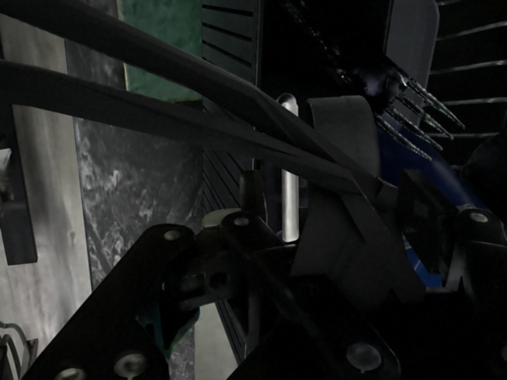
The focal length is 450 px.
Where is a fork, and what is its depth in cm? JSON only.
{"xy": [359, 76], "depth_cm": 20.1}
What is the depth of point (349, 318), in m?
0.082
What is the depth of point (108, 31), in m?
0.061
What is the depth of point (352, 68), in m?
0.202
